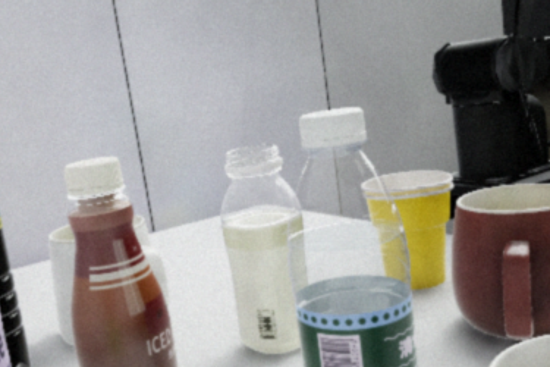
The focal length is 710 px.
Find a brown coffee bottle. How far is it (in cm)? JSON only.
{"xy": [109, 347], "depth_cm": 38.8}
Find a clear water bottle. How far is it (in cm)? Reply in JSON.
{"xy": [364, 319], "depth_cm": 34.0}
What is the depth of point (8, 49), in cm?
87.2
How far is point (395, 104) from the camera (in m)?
1.22
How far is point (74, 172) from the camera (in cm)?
38.4
